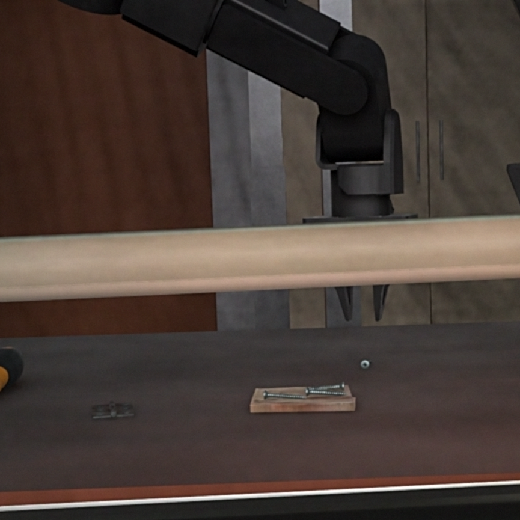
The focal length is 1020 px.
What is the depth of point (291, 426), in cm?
75.5
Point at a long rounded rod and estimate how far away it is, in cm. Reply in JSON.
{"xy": [480, 243], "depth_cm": 54.1}
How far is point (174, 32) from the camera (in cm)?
90.2
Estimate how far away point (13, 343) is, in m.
1.241
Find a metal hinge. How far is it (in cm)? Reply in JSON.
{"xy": [124, 407], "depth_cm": 82.9}
